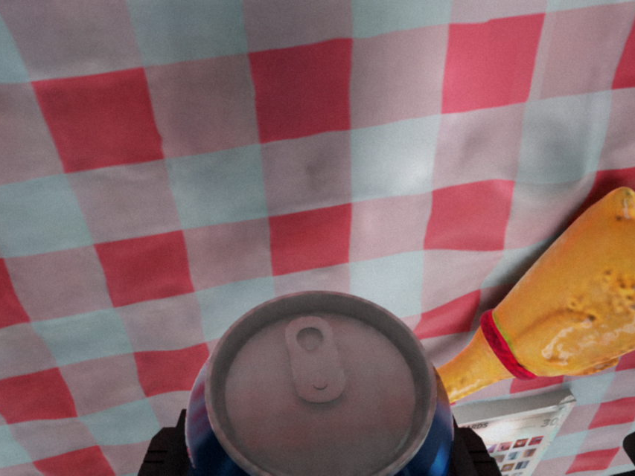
how far away is the surface at x=432, y=260 from the orange rubber chicken at x=598, y=276 -> Looks like 7.9 centimetres.
How far from the camera would you say the orange rubber chicken at x=598, y=276 is? -> Estimated at 27.7 centimetres.
what depth is the surface at x=609, y=439 at -> Close to 50.7 centimetres.
Quick check: how far is the surface at x=431, y=43 from the surface at x=88, y=33? -> Best guess: 13.0 centimetres.
